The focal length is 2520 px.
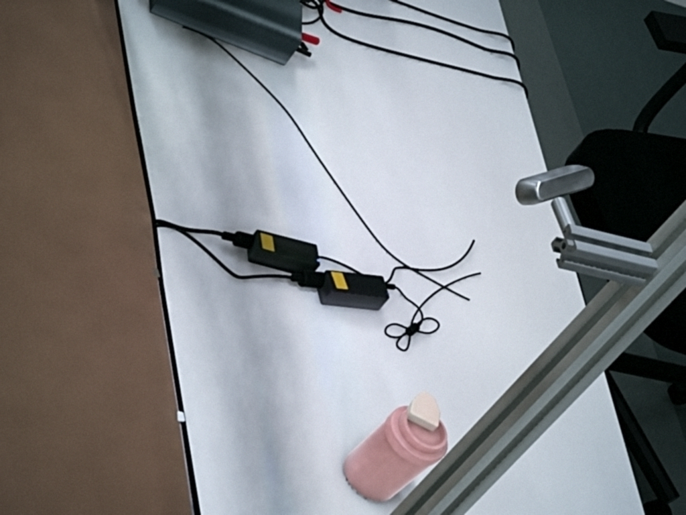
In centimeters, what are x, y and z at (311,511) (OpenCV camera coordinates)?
(-3.9, 32.1, 319.3)

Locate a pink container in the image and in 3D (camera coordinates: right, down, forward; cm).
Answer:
(386,456), at (5.6, 25.3, 320.4)

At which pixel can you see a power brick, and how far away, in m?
(298,257), 3.443 m

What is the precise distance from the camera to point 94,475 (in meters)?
3.04

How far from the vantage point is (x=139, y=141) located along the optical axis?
3482 millimetres

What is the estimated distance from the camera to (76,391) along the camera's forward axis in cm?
310.7

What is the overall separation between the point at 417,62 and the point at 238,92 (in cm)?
39.6

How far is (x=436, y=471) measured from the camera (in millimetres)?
2529

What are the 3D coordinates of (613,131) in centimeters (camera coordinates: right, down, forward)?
(49.0, -22.8, 455.9)

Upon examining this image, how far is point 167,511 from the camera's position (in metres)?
3.06

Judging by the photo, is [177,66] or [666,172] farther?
[666,172]

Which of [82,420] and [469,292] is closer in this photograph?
[82,420]

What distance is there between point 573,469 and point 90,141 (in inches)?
31.90

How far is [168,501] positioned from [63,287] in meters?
0.33

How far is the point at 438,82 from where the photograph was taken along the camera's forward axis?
393.6cm

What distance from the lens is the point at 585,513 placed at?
3.47m

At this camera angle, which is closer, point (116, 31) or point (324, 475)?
point (324, 475)

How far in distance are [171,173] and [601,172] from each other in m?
1.21

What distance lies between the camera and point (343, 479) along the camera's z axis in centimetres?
326.0
